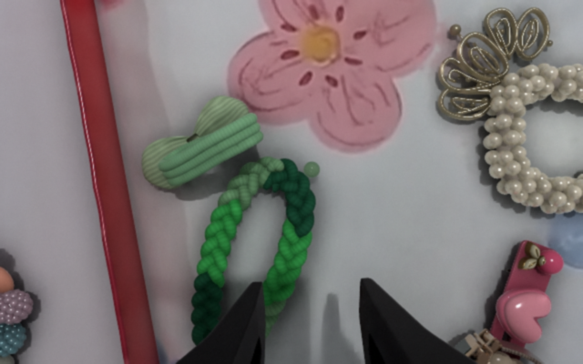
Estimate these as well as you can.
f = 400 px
Shift needed to aim at the white pearl hair tie at <526, 179>, excluding any forward motion? [meters] Round it.
right: 0.08, up: 0.01

What does the arm have to do, in the gripper's frame, to bring its fingertips to the green hair tie at <196, 156>? [meters] Round it.
left: 0.04, up: 0.03, forward: 0.04

What direction, left or right, puts the gripper in line with the green braided hair tie at <214, 256>?
left

Which way should you move, and how far in each direction, so you point directly at pixel <338, 347>? [meters] Round it.
right: 0.01, down: 0.05

I want to know the distance between the gripper fingertips and the pink hair clip. [meters] Round it. Leave out the unit.
0.09

Along the tool's pointing axis, how far past the tip is the green braided hair tie at <214, 256>? [meters] Round it. Leave out the unit.
0.04

